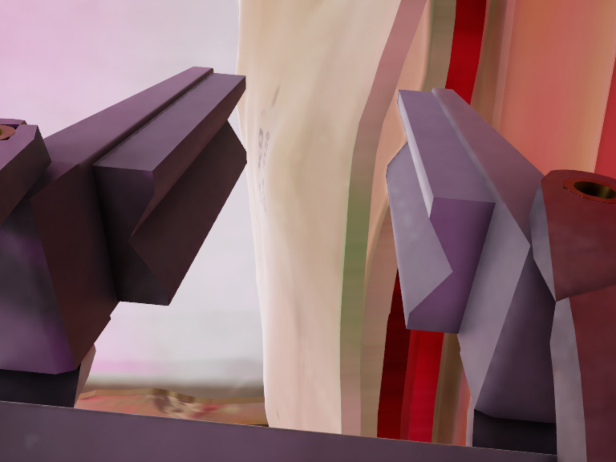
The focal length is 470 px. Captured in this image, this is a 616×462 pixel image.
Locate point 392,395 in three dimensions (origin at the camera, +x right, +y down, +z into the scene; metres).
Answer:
(0.032, 0.062, 0.175)

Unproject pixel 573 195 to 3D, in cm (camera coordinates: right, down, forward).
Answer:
(2.6, -0.3, 4.4)

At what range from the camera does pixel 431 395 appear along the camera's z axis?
175mm

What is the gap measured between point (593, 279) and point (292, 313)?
15.0cm

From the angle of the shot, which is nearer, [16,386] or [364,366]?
[16,386]

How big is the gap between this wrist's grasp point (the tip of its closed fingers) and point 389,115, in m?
0.079

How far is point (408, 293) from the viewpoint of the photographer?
6.8cm

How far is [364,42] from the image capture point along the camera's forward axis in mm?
121

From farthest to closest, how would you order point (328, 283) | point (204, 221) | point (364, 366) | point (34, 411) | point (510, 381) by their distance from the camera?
1. point (364, 366)
2. point (328, 283)
3. point (204, 221)
4. point (510, 381)
5. point (34, 411)

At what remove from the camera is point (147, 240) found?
0.067 meters

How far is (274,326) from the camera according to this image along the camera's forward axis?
0.701ft

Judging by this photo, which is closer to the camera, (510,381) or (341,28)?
(510,381)

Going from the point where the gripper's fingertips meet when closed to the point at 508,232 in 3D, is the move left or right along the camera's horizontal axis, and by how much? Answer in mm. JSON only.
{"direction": "right", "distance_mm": 19}

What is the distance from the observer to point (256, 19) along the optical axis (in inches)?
9.21

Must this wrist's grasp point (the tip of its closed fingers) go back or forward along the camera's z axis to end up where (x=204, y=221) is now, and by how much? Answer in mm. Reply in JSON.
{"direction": "back", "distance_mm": 26}

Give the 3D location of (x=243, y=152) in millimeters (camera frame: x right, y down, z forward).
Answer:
(-15, -19, 112)

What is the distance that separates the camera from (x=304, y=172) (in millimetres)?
147

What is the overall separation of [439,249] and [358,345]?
7.1cm

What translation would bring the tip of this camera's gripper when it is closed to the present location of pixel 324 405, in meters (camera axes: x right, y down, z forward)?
(0.003, 0.081, 0.044)

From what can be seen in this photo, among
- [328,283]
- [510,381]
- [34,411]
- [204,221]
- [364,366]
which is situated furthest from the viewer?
[364,366]

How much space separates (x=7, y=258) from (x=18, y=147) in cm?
1.2

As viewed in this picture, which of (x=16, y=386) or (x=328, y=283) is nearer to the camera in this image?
(x=16, y=386)

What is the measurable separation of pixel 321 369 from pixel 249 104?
14.4 centimetres

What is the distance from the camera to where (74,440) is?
0.025 m

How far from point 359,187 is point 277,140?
0.062 meters

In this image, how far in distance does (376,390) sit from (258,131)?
0.396 ft

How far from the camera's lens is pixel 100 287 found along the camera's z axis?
64 millimetres
